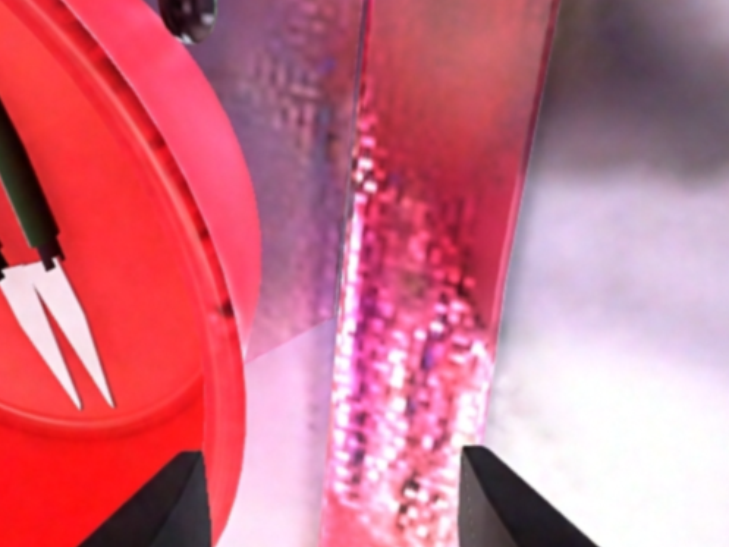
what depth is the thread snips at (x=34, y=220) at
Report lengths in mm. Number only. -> 179
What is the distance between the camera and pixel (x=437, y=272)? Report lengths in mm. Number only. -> 164
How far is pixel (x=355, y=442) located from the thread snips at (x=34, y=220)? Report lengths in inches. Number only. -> 3.2
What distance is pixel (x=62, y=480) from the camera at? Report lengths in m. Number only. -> 0.202
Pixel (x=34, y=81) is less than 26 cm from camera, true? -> yes
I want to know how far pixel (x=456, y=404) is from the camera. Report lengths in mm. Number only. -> 176
